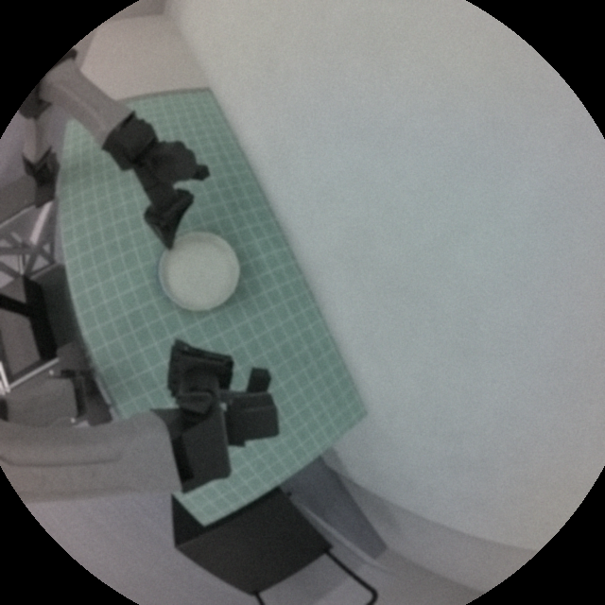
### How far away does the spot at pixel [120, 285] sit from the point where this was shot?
442 mm.

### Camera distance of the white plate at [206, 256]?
508 mm from the camera.

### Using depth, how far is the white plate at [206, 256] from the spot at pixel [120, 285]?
About 227 mm.

